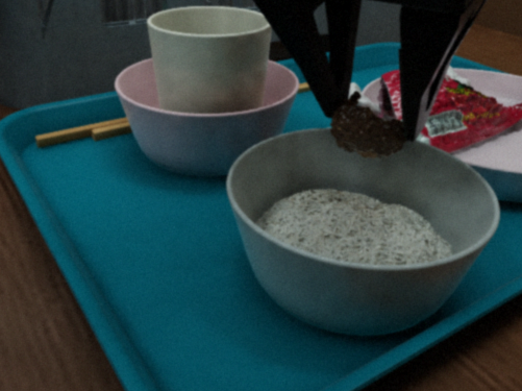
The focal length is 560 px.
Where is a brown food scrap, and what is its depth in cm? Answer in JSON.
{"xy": [364, 131], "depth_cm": 25.2}
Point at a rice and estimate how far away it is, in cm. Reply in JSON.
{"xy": [349, 225], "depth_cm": 25.2}
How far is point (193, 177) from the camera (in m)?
0.35
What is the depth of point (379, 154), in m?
0.26
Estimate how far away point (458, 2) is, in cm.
18.1
